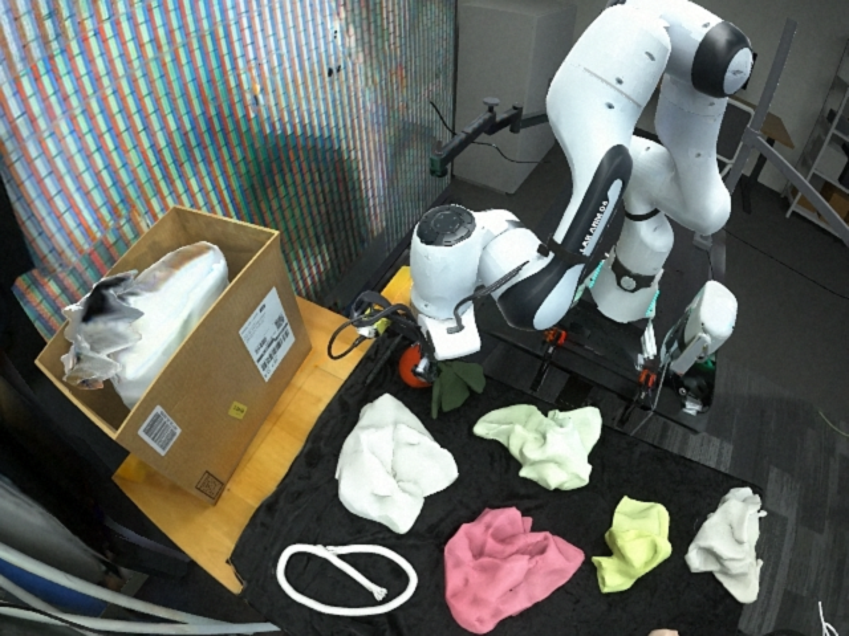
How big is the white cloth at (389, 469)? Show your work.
True size ≈ 16.9 cm
Edge pixels: (350, 433), (424, 501)
Apparent size = √((424 − 350)² + (501 − 433)²) = 100 px
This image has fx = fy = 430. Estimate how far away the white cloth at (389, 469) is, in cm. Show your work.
Distance = focal length × true size / apparent size = 430 × 16.9 / 100 = 72.7 cm
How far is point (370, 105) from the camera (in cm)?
146.4
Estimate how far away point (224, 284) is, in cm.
65.2
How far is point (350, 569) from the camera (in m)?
0.588
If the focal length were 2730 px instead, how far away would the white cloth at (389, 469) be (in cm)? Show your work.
Distance = focal length × true size / apparent size = 2730 × 16.9 / 100 = 461.4 cm
